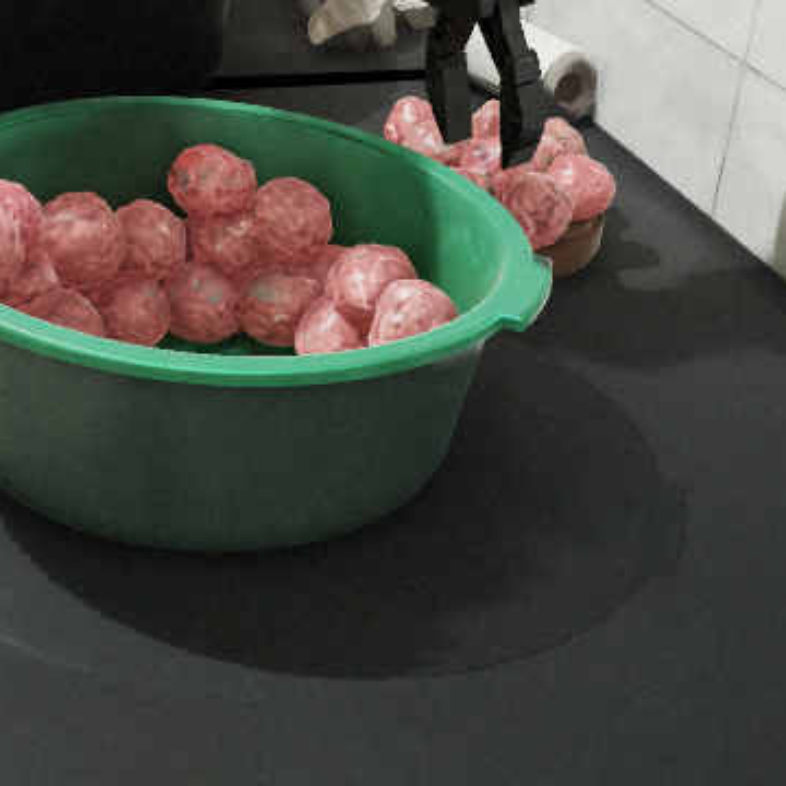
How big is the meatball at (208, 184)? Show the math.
Actual span ≈ 6.3 cm
Opposite edges: (172, 166), (246, 203)
Apparent span = √((246 − 172)² + (203 − 166)²) = 83 px
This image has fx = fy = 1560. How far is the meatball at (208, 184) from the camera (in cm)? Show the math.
Depth = focal length × actual span / apparent span = 1560 × 6.3 / 83 = 118.4 cm
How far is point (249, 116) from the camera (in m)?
1.23
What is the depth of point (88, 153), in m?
1.21
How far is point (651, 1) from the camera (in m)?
1.61
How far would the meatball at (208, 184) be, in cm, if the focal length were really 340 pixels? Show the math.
Depth = focal length × actual span / apparent span = 340 × 6.3 / 83 = 25.8 cm
